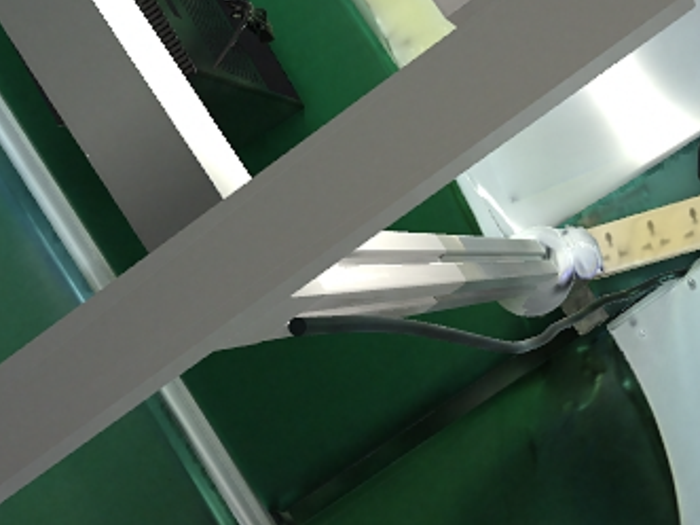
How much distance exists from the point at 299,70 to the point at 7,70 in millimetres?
360

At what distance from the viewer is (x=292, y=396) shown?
1785 millimetres

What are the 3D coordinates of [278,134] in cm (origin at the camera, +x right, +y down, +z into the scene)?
(-8.1, -14.5, 178.8)

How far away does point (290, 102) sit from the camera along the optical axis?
5.671 ft

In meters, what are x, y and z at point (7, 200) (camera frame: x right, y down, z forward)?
(-0.405, -0.074, 1.874)

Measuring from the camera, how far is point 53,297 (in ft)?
6.099

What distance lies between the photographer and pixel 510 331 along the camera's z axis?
172.3 cm

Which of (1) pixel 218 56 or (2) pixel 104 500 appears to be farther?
(2) pixel 104 500

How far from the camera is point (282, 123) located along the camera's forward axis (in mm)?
1787

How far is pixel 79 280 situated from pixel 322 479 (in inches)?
14.47

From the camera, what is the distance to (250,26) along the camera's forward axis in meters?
1.635

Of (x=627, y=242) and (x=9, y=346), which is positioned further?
(x=9, y=346)

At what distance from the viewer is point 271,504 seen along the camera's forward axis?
1797 millimetres

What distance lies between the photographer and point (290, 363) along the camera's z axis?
1786 mm

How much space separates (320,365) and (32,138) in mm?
438

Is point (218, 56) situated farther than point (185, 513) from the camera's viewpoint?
No

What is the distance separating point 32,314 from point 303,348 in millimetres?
333
